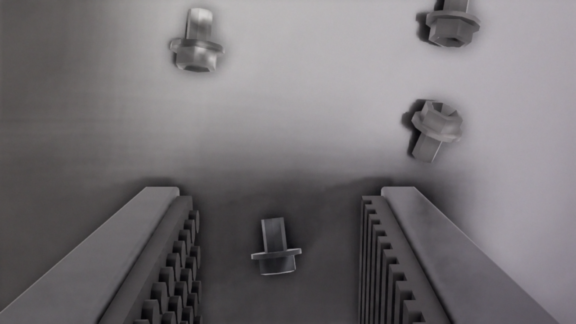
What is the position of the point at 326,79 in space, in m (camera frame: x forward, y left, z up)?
(0.094, -0.006, 0.012)

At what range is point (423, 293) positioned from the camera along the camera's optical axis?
57 mm

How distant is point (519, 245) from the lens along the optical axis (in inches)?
3.94

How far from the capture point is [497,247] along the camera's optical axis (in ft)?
0.329

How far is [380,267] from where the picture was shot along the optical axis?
0.070 meters

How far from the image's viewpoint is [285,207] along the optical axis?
0.324ft

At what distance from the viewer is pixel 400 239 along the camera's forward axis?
0.232 feet

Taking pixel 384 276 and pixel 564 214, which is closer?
pixel 384 276

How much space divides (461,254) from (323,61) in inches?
1.58

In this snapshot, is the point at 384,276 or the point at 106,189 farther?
the point at 106,189

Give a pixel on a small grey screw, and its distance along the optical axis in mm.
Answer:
(447, 127), 89 mm

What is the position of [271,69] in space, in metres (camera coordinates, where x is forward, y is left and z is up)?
(0.094, 0.002, 0.014)

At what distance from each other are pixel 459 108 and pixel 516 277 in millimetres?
29

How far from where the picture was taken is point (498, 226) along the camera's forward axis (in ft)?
0.326

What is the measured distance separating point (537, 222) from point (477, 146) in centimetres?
1.6

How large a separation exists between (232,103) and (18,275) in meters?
0.044

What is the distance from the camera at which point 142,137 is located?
0.315ft

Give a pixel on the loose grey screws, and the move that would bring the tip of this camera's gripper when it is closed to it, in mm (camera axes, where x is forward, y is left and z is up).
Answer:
(450, 30), offset (-3, -23, 33)
